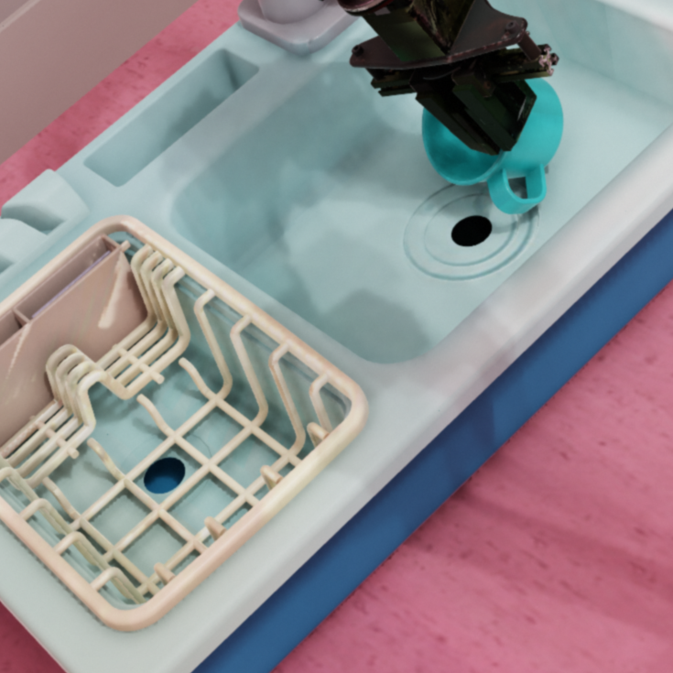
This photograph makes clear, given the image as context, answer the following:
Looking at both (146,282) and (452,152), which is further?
(452,152)

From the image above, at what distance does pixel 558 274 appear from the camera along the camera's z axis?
0.71m

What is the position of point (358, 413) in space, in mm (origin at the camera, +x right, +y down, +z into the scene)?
(9, 31, 684)

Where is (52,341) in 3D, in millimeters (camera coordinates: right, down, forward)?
(-133, 3, 788)

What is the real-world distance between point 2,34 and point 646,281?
147.9 cm

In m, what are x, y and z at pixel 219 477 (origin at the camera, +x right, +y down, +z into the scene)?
(-0.053, 0.063, 0.758)

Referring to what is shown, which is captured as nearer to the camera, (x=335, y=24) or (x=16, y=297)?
(x=16, y=297)

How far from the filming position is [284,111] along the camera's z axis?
84.1 centimetres

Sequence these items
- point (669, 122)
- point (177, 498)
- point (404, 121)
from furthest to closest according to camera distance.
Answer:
point (404, 121) > point (669, 122) > point (177, 498)

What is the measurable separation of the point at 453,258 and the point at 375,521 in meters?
0.16

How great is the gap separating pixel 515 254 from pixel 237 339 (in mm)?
153

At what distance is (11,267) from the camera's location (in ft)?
2.65

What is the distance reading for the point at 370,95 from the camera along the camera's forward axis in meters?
0.87

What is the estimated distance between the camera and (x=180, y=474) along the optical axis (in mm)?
806

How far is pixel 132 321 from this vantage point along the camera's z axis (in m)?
0.81

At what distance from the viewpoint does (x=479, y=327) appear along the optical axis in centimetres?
70.3

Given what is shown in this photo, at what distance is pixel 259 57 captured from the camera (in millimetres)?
863

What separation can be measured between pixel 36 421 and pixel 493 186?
24.3cm

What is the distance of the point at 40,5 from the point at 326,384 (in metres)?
1.52

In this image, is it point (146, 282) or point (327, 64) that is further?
point (327, 64)

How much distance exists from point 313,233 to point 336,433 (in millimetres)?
200

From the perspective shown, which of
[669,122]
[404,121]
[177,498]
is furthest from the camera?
[404,121]

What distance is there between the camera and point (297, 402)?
750 millimetres
